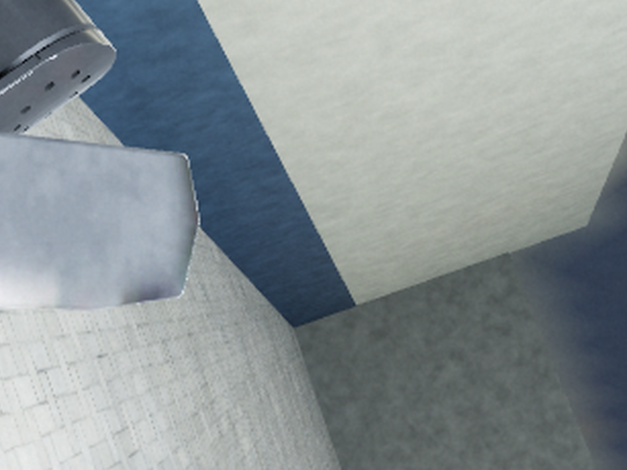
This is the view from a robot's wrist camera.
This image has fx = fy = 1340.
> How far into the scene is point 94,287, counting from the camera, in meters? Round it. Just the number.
0.22
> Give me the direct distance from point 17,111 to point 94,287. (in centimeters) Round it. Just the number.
40
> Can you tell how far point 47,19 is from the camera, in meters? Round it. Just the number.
0.59
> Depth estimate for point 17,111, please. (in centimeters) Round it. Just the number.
60
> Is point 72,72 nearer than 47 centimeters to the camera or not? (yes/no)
no
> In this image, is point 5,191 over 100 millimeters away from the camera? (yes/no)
yes
